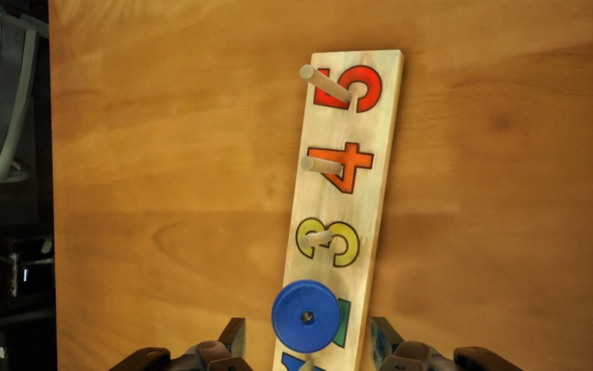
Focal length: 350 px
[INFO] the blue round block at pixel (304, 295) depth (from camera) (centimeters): 19
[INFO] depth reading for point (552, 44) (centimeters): 17
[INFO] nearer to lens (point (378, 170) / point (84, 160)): point (378, 170)
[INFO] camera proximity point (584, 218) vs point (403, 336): point (584, 218)
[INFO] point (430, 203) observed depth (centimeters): 19
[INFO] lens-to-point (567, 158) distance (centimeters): 16
